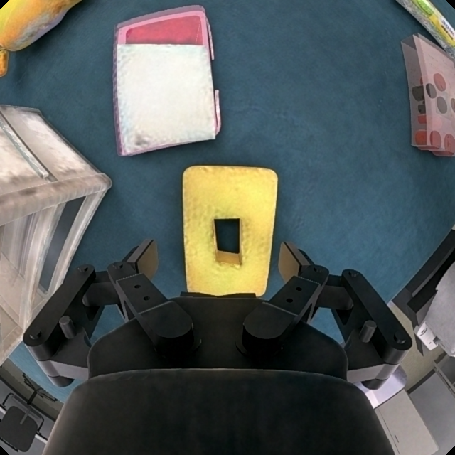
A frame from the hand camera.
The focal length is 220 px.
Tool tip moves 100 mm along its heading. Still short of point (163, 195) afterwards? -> No
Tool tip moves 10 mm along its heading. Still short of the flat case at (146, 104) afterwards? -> Yes
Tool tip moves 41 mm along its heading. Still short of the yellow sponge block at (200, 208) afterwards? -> No
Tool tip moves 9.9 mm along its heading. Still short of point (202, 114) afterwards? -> Yes
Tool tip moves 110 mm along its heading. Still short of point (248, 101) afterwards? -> No
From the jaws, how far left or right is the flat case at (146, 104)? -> From here, 54 mm to the left.
